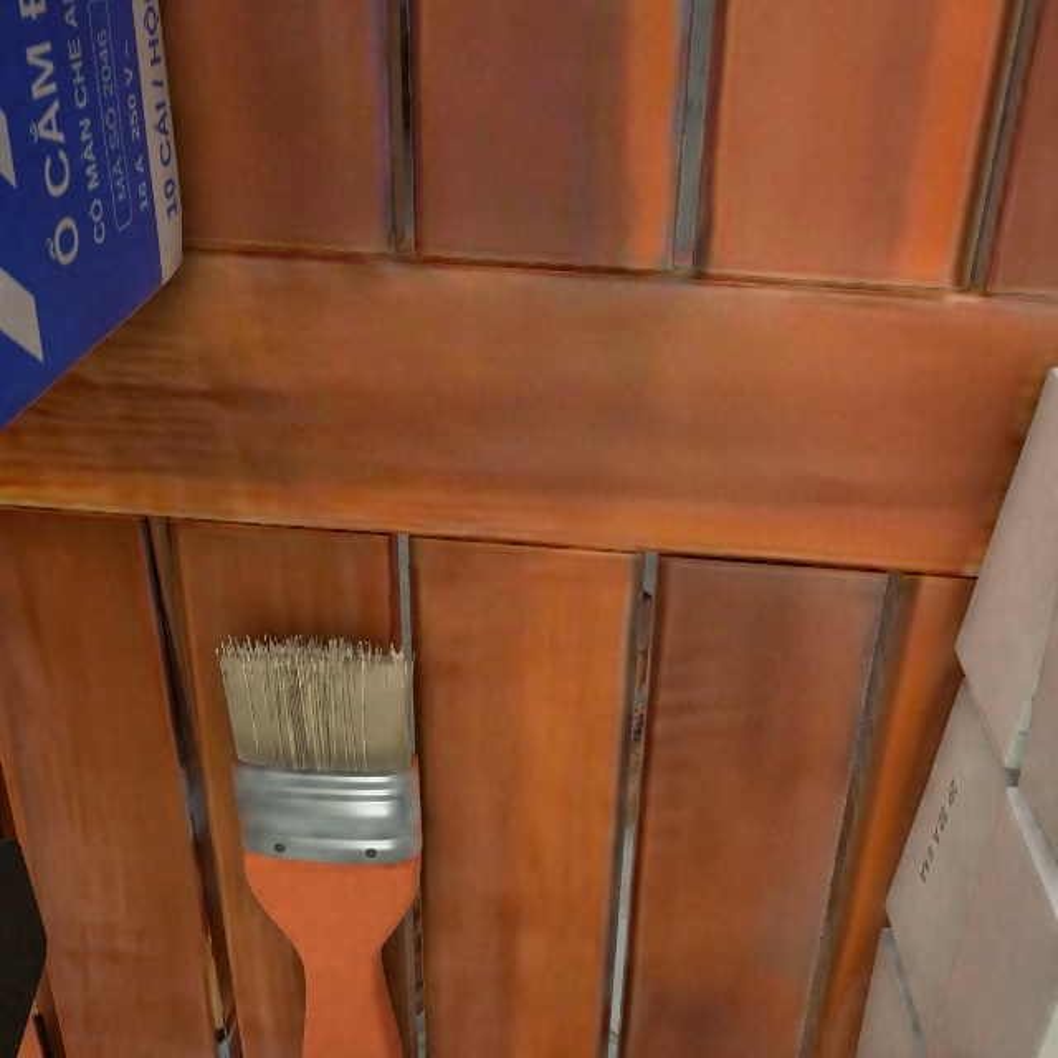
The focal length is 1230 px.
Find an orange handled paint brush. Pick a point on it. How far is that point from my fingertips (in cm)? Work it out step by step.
Where the fingertips would meet: pixel (561, 909), depth ≈ 10.8 cm
Orange handled paint brush: pixel (329, 743), depth ≈ 22.7 cm
Ahead = object depth − fingertip depth = 22.7 − 10.8 = 11.9 cm
Right of the fingertips ≈ -4.0 cm
Down from the fingertips ≈ 0.6 cm
Distance = √(ahead² + right² + down²) = √(11.9² + (-4.0)² + 0.6²) = 12.6 cm
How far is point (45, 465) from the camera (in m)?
0.216
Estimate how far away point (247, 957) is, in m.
0.270
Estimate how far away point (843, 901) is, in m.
0.249
